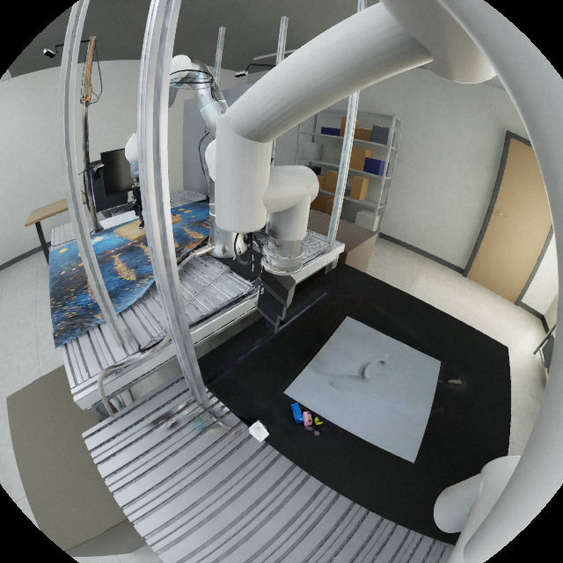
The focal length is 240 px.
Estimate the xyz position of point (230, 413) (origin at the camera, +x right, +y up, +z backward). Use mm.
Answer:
(-123, -317, -503)

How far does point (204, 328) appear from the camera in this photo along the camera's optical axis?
60.9 centimetres

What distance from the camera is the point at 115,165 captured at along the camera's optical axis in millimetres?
1264

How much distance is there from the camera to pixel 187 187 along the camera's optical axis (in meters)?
1.92

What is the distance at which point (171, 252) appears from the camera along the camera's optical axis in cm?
30.2

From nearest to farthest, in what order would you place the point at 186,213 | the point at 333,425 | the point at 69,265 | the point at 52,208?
the point at 333,425 < the point at 69,265 < the point at 186,213 < the point at 52,208

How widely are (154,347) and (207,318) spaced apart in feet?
0.55

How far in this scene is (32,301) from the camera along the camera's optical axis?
4.793ft

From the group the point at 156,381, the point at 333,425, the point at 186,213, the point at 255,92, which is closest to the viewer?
the point at 255,92

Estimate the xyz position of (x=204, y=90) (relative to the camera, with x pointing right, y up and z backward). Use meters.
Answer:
(-0.268, 0.665, -0.613)

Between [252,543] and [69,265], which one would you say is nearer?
[252,543]

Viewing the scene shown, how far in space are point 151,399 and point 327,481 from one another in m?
0.46

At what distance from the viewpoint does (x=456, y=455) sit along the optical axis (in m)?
0.39

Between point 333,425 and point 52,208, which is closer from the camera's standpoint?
point 333,425

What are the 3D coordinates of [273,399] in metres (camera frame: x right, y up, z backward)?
(-0.021, -0.296, -0.547)

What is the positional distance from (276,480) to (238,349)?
0.39 meters

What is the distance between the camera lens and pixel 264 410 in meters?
0.52

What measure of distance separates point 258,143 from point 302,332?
0.60m

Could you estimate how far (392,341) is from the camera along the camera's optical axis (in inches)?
29.26

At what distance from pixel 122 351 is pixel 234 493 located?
422mm

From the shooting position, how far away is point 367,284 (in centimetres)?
103.5

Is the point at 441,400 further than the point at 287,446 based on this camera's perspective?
Yes

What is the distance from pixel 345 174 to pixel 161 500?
1.21 metres
